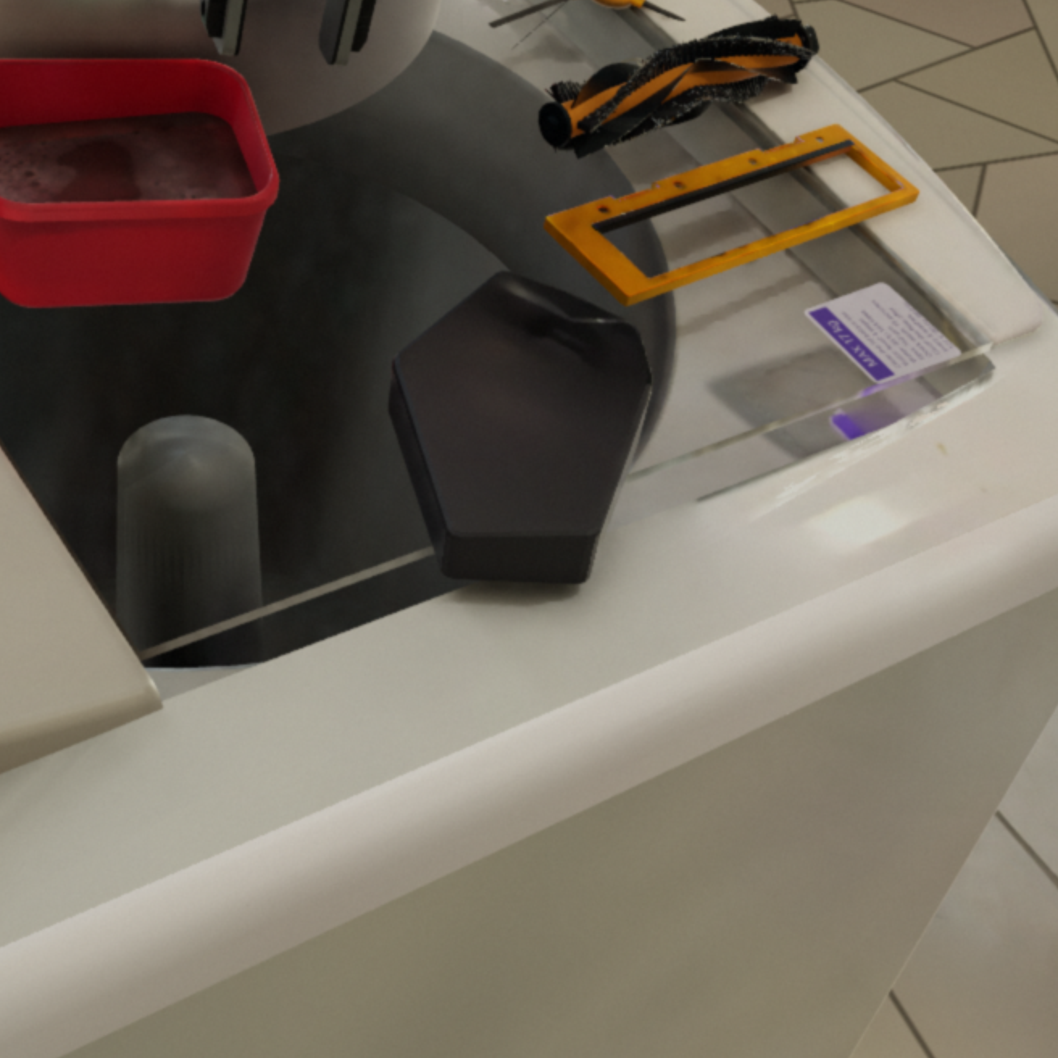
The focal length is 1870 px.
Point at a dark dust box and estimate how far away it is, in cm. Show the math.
Location: (500, 389)
Endpoints: (388, 392), (625, 475)
Apparent size = sqrt((625 - 388)^2 + (475 - 392)^2) = 251 px
True size: about 9.9 cm
Depth = focal length * true size / apparent size = 1870 * 9.9 / 251 = 73.8 cm
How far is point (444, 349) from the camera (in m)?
0.729
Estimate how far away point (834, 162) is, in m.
0.917
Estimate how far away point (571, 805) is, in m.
0.693
